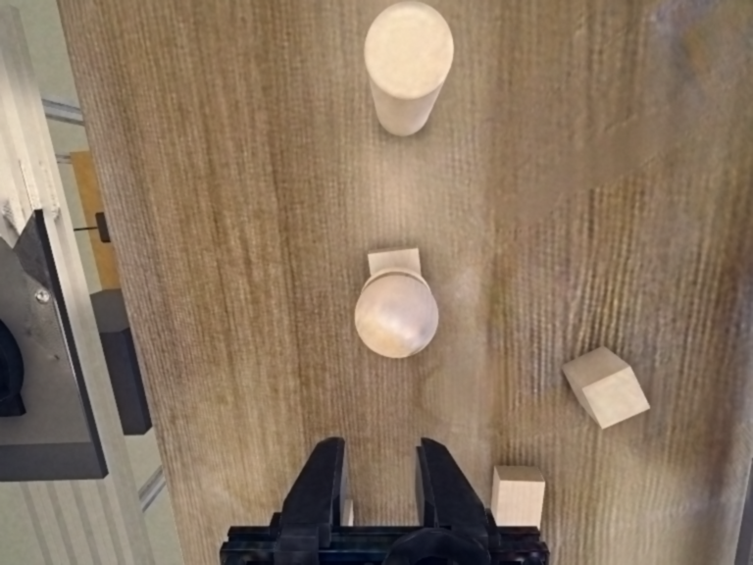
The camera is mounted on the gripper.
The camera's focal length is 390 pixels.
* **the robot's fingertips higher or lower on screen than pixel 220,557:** higher
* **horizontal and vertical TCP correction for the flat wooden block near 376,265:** 0 cm left / 7 cm up
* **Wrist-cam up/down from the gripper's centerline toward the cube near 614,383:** up
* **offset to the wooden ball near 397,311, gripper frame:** 1 cm right / 6 cm up / 3 cm forward
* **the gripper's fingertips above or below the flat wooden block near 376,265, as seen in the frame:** below
